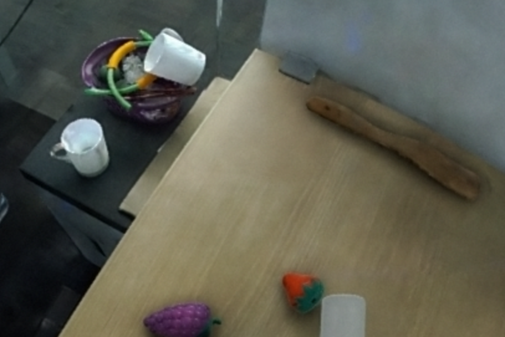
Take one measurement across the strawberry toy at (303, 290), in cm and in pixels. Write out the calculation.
Actual size ≈ 4.3 cm
Edge pixels: (303, 275), (303, 313)
Size in the image = 313 - 275 = 38 px
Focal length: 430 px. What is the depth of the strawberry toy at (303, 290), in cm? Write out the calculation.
Distance = focal length * actual size / size in the image = 430 * 4.3 / 38 = 48.7 cm
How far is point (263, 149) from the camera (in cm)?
58.2
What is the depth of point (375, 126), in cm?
60.3
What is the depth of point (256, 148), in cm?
58.3
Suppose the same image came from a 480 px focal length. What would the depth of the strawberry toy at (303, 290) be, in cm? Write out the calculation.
Distance = focal length * actual size / size in the image = 480 * 4.3 / 38 = 54.3 cm
